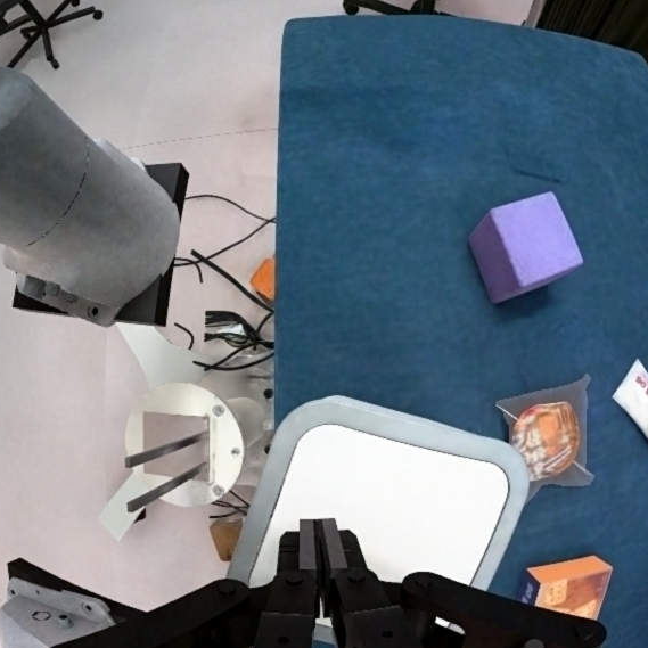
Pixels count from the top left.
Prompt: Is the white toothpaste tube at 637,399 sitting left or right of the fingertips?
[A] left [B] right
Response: B

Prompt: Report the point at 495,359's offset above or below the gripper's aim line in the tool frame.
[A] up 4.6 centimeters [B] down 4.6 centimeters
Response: A

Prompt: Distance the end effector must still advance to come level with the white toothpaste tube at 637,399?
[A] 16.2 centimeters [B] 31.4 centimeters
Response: A

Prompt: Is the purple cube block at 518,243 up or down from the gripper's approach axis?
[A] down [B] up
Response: B

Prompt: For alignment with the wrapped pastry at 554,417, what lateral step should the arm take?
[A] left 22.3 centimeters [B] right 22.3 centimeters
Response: B

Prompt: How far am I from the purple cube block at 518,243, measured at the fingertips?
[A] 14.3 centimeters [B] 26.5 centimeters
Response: B

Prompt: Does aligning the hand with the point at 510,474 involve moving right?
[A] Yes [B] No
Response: A

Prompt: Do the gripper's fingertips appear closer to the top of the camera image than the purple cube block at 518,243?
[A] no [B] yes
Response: A

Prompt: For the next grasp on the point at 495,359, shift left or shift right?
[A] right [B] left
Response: A

